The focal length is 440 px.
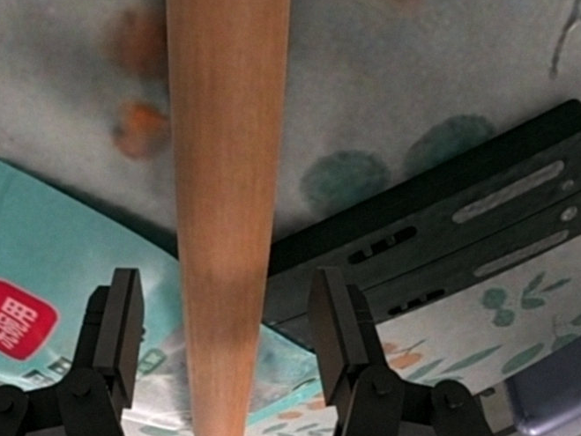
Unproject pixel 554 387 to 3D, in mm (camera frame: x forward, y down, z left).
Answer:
(416, 183, -309)

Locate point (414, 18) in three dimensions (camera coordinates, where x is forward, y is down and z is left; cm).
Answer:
(11.0, -5.4, -3.6)

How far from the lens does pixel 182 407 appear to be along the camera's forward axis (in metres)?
0.216

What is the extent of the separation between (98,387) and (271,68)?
0.080 metres

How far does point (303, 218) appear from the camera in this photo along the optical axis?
16.0cm

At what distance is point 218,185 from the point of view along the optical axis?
3.89 inches

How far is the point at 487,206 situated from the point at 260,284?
8.3 cm

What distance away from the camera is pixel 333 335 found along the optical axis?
11.3 centimetres

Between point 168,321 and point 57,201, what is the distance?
6.7 cm

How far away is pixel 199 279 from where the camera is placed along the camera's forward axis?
0.119 m

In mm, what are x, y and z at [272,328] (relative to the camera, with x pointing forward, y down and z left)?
(185, 48, 7)

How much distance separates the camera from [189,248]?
0.114 meters

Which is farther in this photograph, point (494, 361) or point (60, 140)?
point (494, 361)

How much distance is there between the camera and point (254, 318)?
0.136 metres

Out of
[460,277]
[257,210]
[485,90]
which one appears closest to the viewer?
[257,210]

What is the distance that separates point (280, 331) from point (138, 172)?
0.309 feet

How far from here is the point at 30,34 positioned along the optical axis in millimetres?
96

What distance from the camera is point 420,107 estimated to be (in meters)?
0.131

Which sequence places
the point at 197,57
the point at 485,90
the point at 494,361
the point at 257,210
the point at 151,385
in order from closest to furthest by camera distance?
the point at 197,57, the point at 257,210, the point at 485,90, the point at 151,385, the point at 494,361

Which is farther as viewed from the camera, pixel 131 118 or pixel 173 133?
pixel 131 118

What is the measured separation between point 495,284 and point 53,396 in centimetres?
20.4

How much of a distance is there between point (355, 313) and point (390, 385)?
29 millimetres

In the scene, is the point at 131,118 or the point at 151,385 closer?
the point at 131,118
